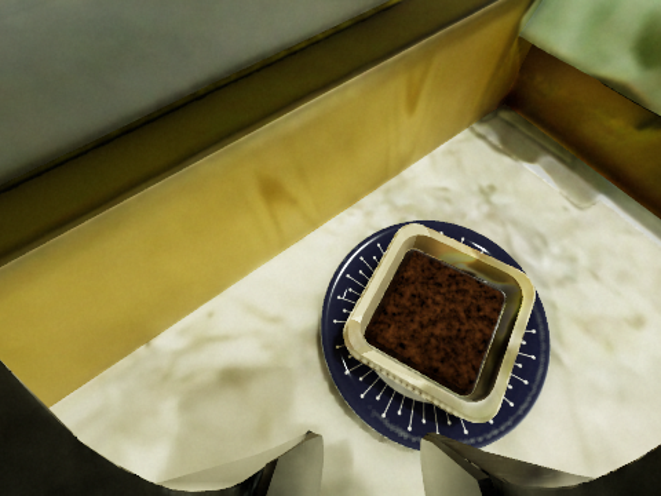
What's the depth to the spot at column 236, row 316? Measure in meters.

Roughly 0.233 meters.

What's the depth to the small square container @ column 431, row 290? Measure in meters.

Roughly 0.183 meters.

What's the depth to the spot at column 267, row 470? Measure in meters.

Roughly 0.055 meters.

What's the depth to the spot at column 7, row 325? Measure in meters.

Roughly 0.154 meters.

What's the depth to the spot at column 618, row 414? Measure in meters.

Roughly 0.173 meters.

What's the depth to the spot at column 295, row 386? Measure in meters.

Roughly 0.208 meters.

